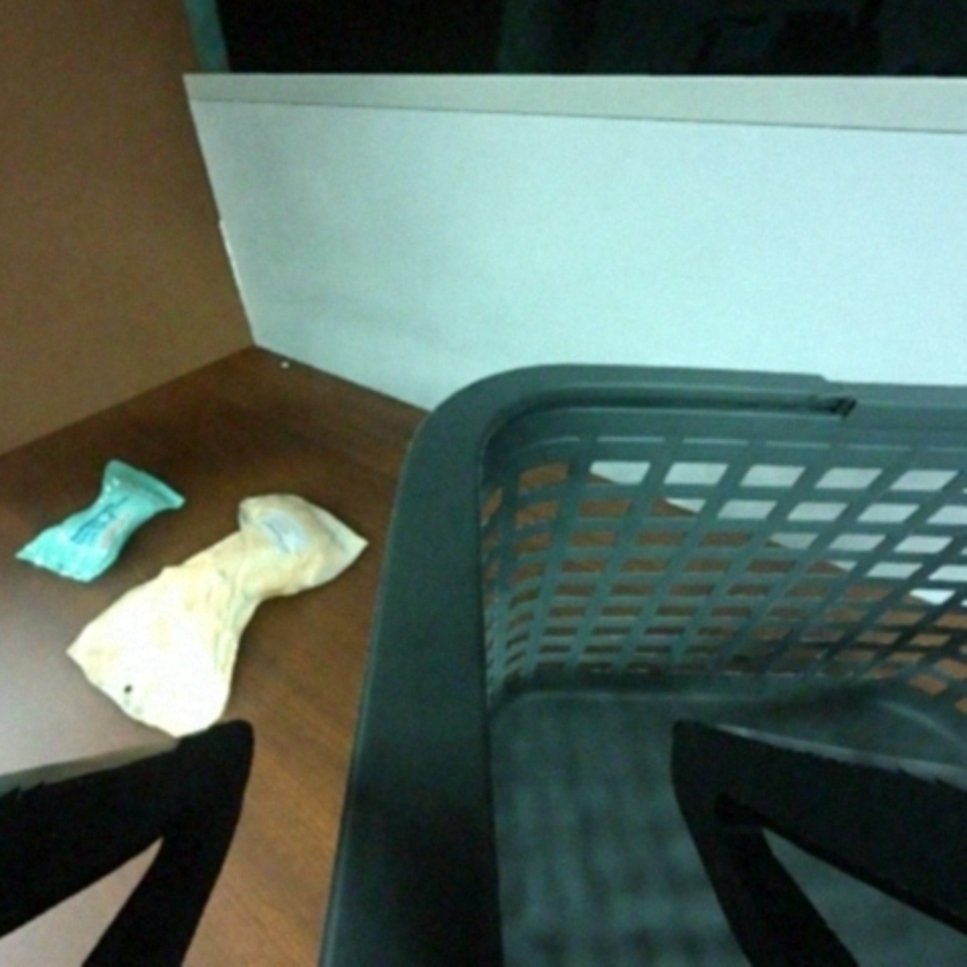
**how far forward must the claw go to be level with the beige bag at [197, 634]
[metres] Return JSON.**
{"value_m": 0.242}

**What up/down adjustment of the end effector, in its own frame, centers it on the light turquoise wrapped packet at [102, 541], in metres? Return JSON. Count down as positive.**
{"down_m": -0.009}

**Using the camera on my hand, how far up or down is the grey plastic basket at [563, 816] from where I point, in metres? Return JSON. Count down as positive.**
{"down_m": 0.149}

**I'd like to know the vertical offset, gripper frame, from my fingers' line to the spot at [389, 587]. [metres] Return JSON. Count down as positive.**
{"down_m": -0.029}

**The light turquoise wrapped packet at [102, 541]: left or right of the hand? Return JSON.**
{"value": "left"}

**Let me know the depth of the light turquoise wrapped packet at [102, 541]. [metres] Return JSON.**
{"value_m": 0.369}

